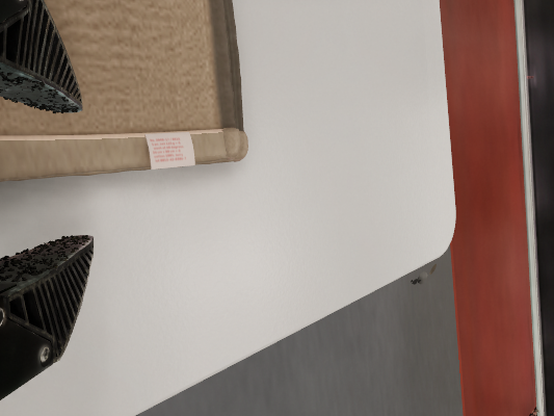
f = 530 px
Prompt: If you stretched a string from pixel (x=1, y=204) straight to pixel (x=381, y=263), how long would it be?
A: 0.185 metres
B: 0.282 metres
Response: B

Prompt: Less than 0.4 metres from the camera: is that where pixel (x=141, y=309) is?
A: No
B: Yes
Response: B

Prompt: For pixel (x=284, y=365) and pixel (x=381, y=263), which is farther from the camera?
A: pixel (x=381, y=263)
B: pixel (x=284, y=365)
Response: B

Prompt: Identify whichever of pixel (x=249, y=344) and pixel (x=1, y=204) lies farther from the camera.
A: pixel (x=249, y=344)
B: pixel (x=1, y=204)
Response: A

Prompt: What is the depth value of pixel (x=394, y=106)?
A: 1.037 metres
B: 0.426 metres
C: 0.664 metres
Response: B

